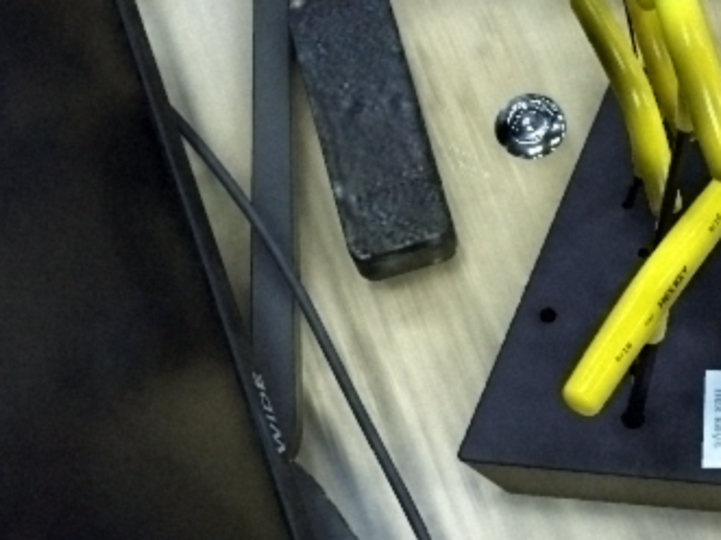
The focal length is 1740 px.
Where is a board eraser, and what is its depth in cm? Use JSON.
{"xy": [367, 81], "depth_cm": 74.9}
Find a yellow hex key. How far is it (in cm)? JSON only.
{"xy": [617, 64], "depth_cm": 63.7}
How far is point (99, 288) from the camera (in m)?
0.56
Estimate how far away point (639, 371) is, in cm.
64.5
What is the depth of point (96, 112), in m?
0.63
